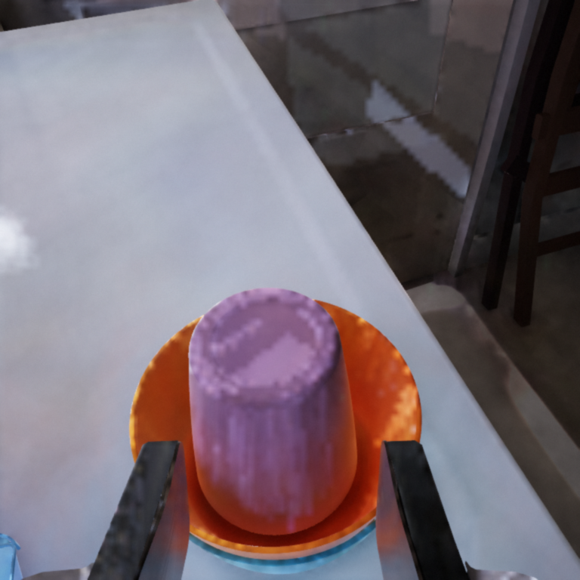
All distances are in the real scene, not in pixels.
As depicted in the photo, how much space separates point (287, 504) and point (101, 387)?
14.3 cm

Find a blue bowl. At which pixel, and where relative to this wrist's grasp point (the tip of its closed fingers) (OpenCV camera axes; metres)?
(262, 564), offset (-0.008, 0.064, 0.104)

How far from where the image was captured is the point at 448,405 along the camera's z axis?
0.31m

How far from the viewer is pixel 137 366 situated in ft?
1.09

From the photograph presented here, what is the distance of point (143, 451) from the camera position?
0.316 feet

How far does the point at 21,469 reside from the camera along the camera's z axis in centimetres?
29.2

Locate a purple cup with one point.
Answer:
(278, 359)

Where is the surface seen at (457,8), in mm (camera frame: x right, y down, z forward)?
(304, -512, 1058)

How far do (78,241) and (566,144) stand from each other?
1351 millimetres

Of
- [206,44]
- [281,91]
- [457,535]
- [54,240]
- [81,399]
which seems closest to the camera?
[457,535]

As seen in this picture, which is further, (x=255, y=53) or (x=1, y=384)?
(x=255, y=53)

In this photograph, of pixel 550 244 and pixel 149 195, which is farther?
pixel 550 244

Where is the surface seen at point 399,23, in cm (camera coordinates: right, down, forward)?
(19.6, -48.0, 104.6)

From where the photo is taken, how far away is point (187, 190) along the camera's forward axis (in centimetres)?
44.6

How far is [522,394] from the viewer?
4.395ft

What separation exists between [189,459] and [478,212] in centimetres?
129.8

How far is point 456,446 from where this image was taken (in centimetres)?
28.9

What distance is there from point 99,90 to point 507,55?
2.957 ft

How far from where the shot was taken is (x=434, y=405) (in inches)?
12.05
